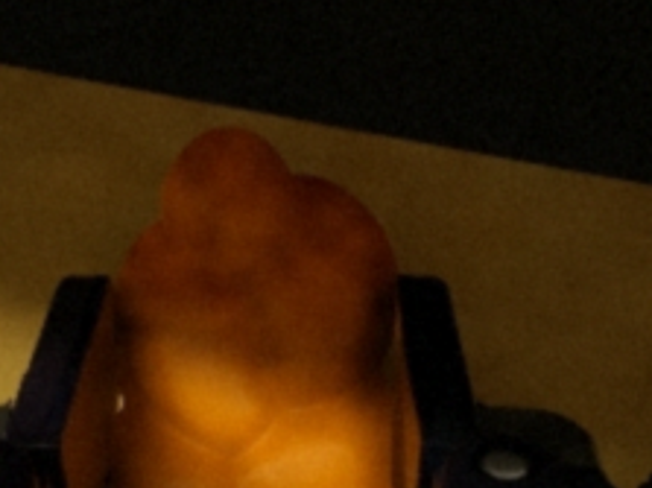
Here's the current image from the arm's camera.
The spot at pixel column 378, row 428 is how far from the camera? 15.6 cm
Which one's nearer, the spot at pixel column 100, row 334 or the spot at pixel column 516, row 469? the spot at pixel column 516, row 469
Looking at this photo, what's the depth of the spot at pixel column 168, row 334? 15.4 cm
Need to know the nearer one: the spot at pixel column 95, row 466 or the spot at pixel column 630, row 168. the spot at pixel column 95, row 466
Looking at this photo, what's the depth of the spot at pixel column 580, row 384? 19.2 cm
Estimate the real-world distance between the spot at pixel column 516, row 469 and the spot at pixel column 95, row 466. 5.3 cm
